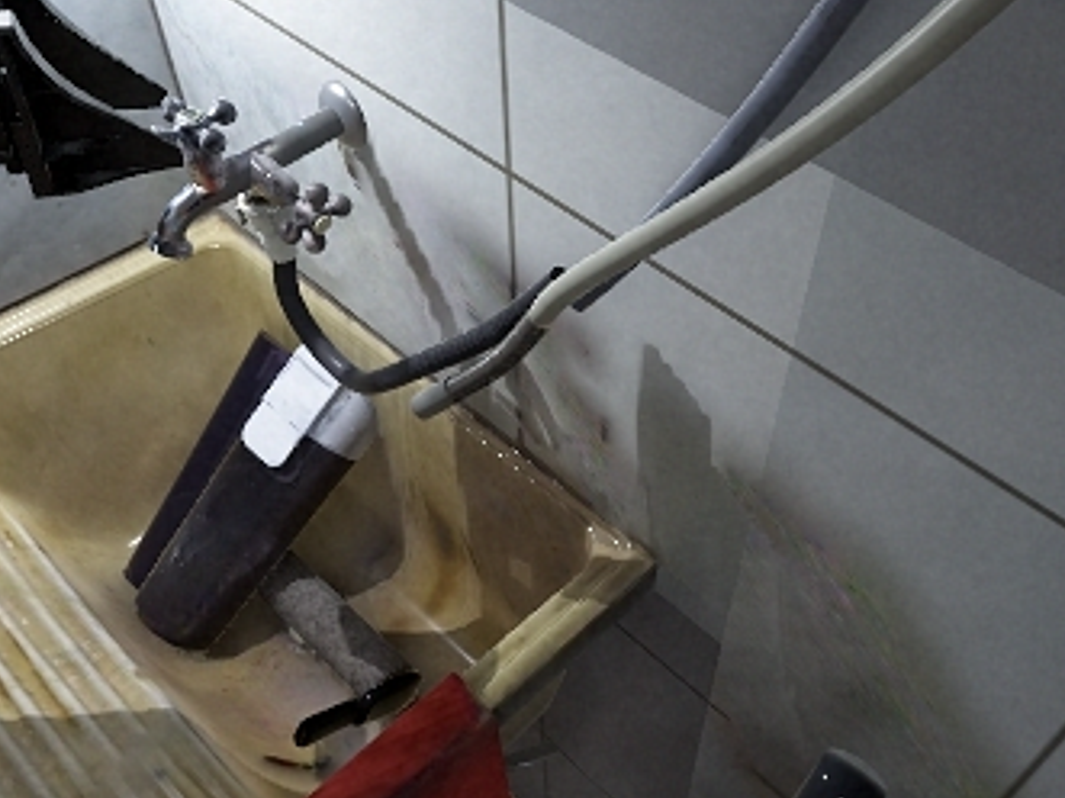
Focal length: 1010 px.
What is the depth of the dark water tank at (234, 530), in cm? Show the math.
Real size ≈ 24.5 cm
Endpoints: (154, 634), (308, 436)
Apparent size = √((308 − 154)² + (634 − 436)²) = 251 px
Depth = focal length × real size ÷ apparent size = 1010 × 24.5 ÷ 251 = 98.6 cm
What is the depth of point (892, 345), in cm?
48.4
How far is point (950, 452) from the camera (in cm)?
49.6
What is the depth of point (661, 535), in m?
0.75
